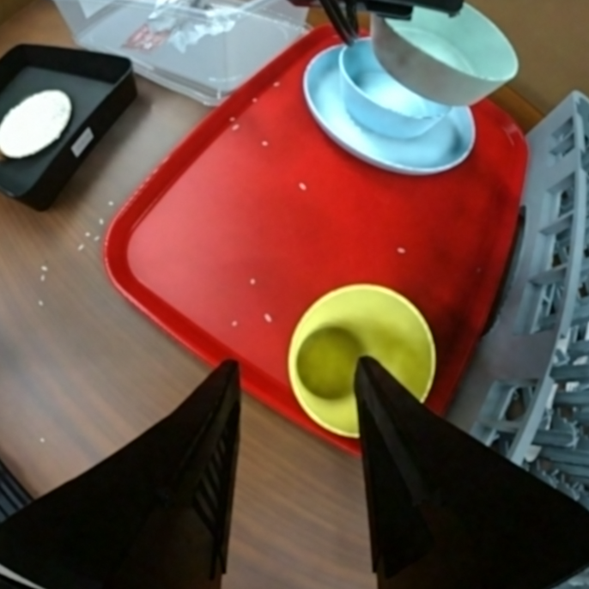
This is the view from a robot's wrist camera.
The camera sees the spot at pixel (x=264, y=343) at a depth of 23.8 cm.
The spot at pixel (x=227, y=183) has a depth from the camera of 26.2 cm.
Straight-line distance, the spot at pixel (x=360, y=326) to the spot at pixel (x=576, y=39): 47.3 cm.
The distance from the camera to the spot at pixel (x=98, y=315) comes out to 23.2 cm.
Measured from the camera, the spot at pixel (x=327, y=561) is 20.8 cm away.
